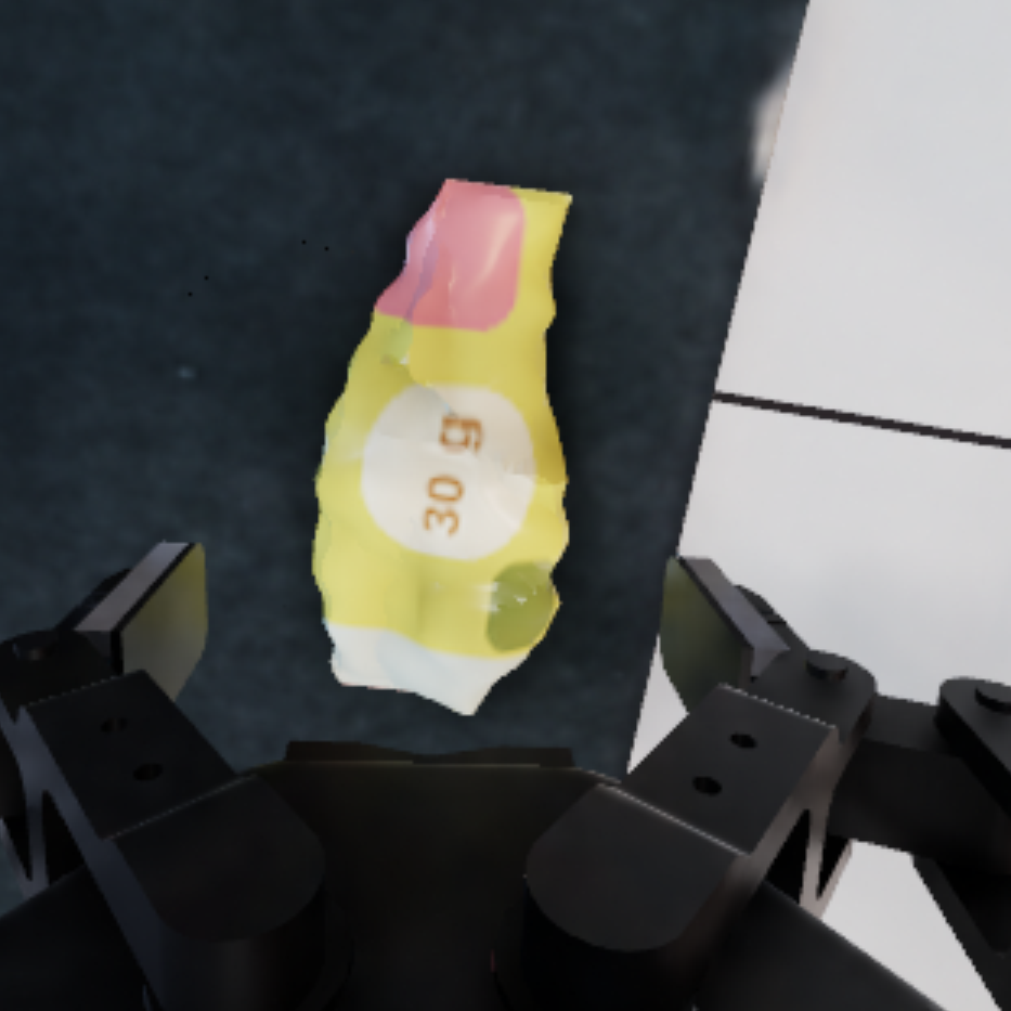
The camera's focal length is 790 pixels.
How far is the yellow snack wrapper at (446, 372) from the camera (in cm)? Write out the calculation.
Real span: about 13.2 cm
Endpoints: (434, 698), (454, 178)
Span in the image = sqrt((454 - 434)^2 + (698 - 178)^2) = 520 px
Depth = focal length * real span / span in the image = 790 * 13.2 / 520 = 20.1 cm
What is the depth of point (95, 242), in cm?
19.6
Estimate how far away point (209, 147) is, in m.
0.19
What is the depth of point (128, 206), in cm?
19.4
